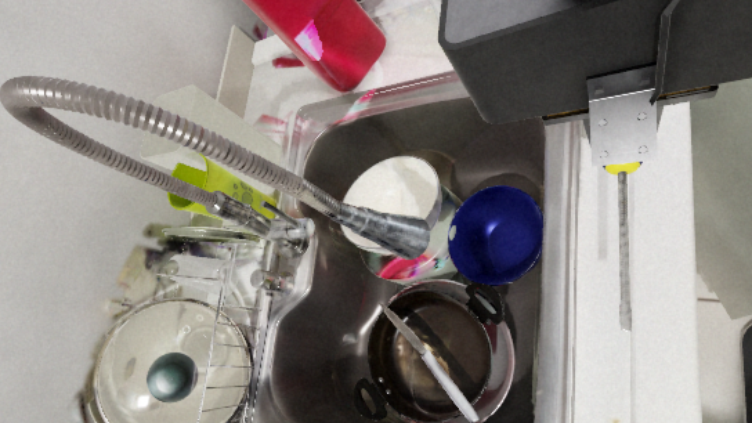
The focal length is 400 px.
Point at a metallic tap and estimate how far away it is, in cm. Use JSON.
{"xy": [402, 230], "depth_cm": 38.0}
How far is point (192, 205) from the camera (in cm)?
50.3
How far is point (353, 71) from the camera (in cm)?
55.8
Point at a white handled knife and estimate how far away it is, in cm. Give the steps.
Pixel: (444, 379)
Endpoints: (389, 308), (476, 421)
Size in pixels = sqrt((476 - 389)^2 + (421 - 308)^2) = 143 px
Actual size: about 17.4 cm
Depth = focal length * actual size / size in pixels = 400 * 17.4 / 143 = 48.7 cm
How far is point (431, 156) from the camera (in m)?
0.651
